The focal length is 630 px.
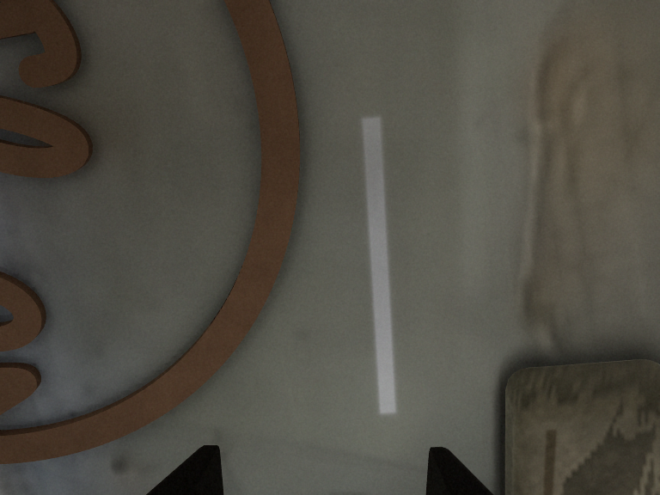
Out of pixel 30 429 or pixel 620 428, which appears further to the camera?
pixel 30 429

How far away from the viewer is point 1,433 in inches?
7.25

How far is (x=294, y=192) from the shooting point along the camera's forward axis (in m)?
0.16

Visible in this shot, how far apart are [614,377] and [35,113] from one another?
0.540 ft

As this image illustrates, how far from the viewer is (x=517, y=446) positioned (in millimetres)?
172

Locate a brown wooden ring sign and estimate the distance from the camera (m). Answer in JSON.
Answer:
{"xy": [276, 201], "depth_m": 0.162}

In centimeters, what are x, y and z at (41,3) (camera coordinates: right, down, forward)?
(-6.7, -5.7, 14.7)

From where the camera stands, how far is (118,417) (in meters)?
0.18

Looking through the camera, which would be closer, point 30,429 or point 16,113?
point 16,113

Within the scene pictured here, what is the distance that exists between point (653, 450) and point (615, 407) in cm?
1.6

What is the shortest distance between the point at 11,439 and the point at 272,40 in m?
0.14

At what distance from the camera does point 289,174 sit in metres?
0.16

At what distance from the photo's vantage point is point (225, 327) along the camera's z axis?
0.17m

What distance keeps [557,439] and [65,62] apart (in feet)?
0.51

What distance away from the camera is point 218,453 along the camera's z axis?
0.11 meters

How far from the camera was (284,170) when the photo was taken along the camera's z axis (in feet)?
0.53

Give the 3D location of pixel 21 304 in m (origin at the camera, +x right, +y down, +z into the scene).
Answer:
(-0.083, 0.015, 0.170)

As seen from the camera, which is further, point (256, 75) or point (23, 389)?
point (23, 389)
